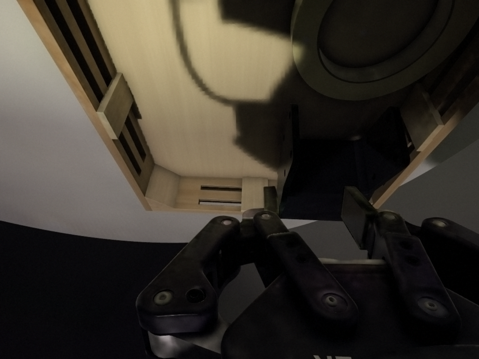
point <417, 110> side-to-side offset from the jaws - 10 cm right
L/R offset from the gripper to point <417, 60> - 8 cm right
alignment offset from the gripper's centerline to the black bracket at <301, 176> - 1 cm right / 2 cm down
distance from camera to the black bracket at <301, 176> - 27 cm
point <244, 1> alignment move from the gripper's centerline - 4 cm left / 12 cm up
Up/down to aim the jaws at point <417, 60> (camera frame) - up
